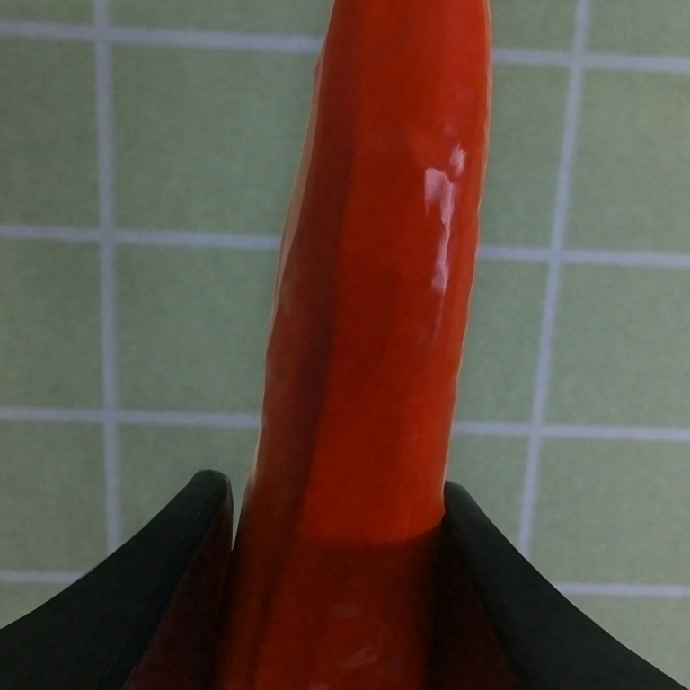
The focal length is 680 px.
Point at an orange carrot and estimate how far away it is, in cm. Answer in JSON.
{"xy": [421, 106], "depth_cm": 7.9}
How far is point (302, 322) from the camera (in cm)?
8.8
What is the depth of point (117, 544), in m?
0.157
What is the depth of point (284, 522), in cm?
9.0
